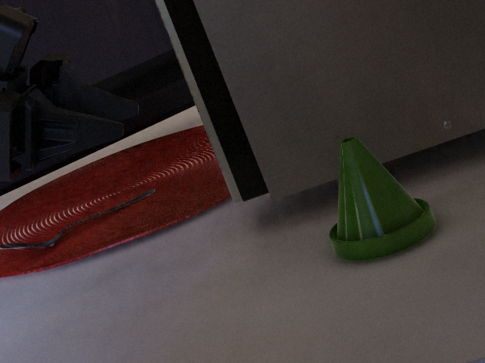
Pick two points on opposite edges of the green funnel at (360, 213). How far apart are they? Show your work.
Physical size ≈ 5.9 cm
Edge pixels: (332, 244), (394, 178)
Size in pixels = √((394 − 332)² + (244 − 178)²) = 91 px
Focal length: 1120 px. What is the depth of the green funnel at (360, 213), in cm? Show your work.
Depth = focal length × physical size / size in pixels = 1120 × 5.9 / 91 = 72.6 cm
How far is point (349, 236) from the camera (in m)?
0.714
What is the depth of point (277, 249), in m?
0.785
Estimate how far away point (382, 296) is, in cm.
64.2
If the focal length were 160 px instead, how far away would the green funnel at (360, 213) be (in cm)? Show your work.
Depth = focal length × physical size / size in pixels = 160 × 5.9 / 91 = 10.4 cm
